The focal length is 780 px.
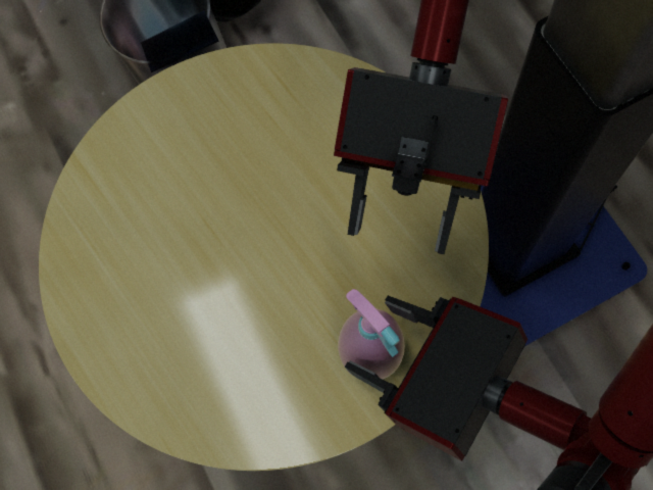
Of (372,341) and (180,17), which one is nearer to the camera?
(372,341)

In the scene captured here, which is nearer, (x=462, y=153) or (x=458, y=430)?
(x=462, y=153)

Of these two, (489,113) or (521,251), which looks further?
(521,251)

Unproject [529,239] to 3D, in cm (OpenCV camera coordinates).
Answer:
(37.4, -1.0, 144.0)

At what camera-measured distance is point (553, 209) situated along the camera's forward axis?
1296 millimetres

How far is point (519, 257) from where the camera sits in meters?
1.54

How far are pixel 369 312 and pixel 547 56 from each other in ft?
1.54

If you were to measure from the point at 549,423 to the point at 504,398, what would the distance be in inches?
1.96

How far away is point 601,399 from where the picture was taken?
658 millimetres

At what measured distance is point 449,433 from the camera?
782mm

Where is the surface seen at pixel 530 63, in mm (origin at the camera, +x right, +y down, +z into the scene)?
(286, -254, 1097)

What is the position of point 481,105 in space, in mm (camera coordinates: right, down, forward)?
(141, -127, 712)

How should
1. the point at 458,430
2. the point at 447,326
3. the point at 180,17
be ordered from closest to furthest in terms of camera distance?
the point at 458,430, the point at 447,326, the point at 180,17

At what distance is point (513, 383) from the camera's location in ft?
2.58

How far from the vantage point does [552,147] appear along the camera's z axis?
1.16m

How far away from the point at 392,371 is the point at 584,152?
1.407 feet

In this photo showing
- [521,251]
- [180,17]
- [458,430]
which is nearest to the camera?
[458,430]

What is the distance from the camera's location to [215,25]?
5.702 feet

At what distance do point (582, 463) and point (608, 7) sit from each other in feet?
1.67

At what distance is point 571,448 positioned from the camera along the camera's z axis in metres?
0.70

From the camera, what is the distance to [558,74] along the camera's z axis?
3.402 ft

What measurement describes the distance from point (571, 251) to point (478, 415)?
1002 mm

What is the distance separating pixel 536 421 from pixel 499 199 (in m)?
0.77
